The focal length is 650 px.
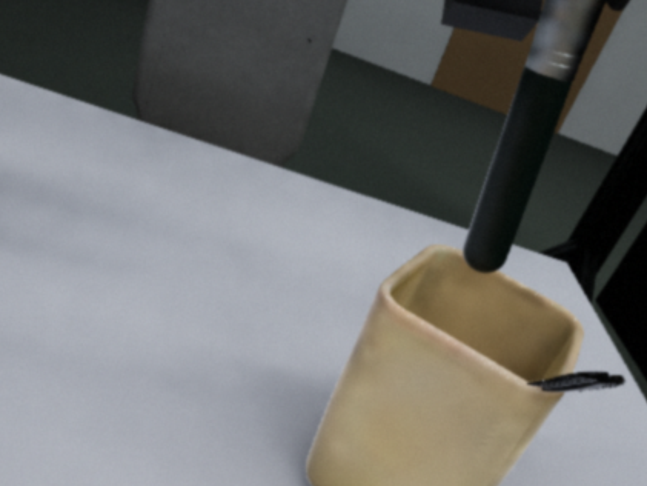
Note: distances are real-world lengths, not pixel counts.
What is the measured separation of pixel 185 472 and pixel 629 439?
0.291 meters

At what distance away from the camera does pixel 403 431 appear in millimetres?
252

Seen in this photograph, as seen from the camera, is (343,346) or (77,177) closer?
(343,346)

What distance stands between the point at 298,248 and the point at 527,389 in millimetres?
280

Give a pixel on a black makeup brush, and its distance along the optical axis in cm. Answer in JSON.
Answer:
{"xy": [535, 105], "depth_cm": 21.2}

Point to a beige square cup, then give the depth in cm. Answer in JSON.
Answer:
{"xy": [452, 342], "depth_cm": 23.1}

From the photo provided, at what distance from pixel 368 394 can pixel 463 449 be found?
43 millimetres

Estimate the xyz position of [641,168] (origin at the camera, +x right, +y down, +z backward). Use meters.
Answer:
(0.798, -0.187, -1.584)

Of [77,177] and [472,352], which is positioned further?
[77,177]

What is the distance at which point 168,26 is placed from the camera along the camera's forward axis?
2.233ft

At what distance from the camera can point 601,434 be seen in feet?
1.316

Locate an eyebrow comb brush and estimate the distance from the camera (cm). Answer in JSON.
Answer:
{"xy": [554, 383], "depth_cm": 21.1}

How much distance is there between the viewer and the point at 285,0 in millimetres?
663

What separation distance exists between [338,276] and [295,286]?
0.043 meters

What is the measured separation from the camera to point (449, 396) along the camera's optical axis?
0.237 m

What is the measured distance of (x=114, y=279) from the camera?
38.3 centimetres

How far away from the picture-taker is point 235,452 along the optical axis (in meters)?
0.299

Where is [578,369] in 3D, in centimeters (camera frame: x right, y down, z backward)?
(18.8, 9.4, -46.2)

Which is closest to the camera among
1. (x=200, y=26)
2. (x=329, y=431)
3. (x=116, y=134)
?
(x=329, y=431)

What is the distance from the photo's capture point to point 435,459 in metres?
0.249
